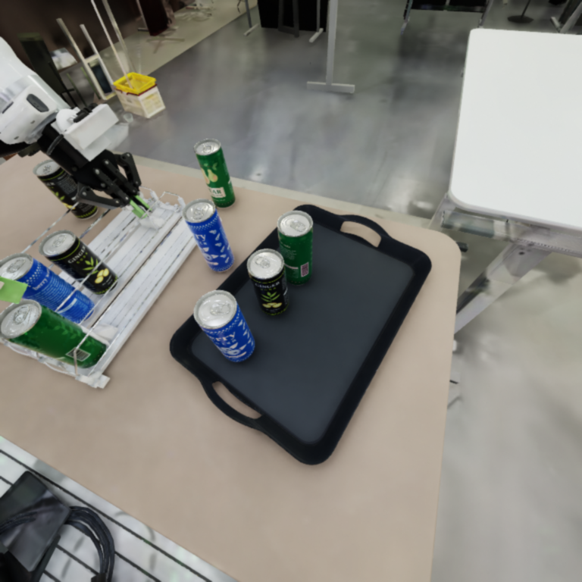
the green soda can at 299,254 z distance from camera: 410mm.
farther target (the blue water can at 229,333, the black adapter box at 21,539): The black adapter box.
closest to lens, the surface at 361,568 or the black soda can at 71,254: The surface at 361,568.
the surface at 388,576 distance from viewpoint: 292mm.
